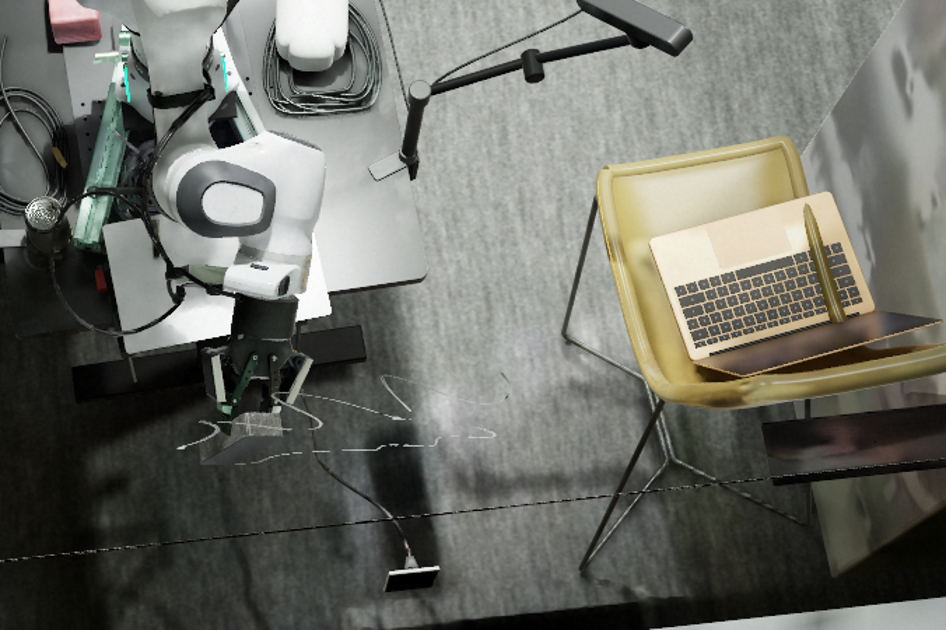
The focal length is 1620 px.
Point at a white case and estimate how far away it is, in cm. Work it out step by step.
Pixel: (308, 2)
Opposite edges: (275, 11), (348, 11)
Apparent span = 348 - 275 = 73 px
Real span ~ 10.9 cm
Depth = focal length * real span / apparent span = 1620 * 10.9 / 73 = 241.9 cm
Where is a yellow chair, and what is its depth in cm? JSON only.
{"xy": [626, 203], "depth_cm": 257.7}
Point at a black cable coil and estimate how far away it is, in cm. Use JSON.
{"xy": [308, 111], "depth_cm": 246.9}
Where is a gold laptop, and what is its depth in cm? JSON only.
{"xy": [768, 273], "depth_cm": 253.4}
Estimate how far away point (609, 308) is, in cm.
332.0
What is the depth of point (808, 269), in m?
2.536
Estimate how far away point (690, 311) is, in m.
2.518
